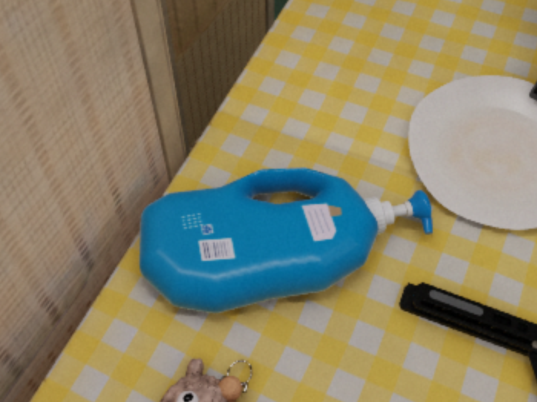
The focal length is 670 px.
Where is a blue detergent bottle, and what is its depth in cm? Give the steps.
Location: (177, 229)
Edges: (139, 262), (372, 213)
Size in the image = sqrt((372 - 139)^2 + (262 - 213)^2) = 238 px
Actual size: about 24.3 cm
Distance = focal length * actual size / size in the image = 670 * 24.3 / 238 = 68.4 cm
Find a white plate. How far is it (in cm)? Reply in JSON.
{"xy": [491, 152], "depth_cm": 79.1}
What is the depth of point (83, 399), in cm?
65.8
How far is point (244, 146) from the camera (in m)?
0.84
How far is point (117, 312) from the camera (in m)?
0.71
